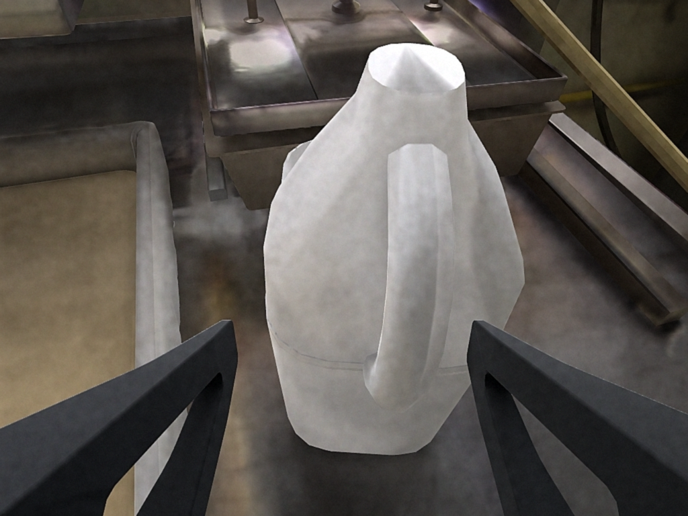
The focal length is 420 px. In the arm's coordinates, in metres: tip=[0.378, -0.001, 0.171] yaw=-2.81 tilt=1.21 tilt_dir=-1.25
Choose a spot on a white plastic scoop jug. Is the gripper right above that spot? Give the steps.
White plastic scoop jug: at (358, 354)
Spot straight below the gripper: (339, 504)
Gap right in the image ≈ 0.006 m
Gap up in the image ≈ 0.027 m
Image right, in the arm's axes = (cos(yaw), sin(yaw)) = (cos(-2.81), sin(-2.81)) = (-0.946, -0.326)
Image up, in the arm's axes = (-sin(yaw), cos(yaw)) = (0.326, -0.946)
Move = gap right × image right + gap up × image up = 0.006 × (-0.946, -0.326) + 0.027 × (0.326, -0.946) = (0.003, -0.027) m
Goal = tip + move = (0.378, -0.001) + (0.003, -0.027) = (0.381, -0.028) m
Distance to move = √(0.003² + (-0.027)²) = 0.027 m
Lined up (within 0.02 m)? 0.027 ≥ 0.02, so no
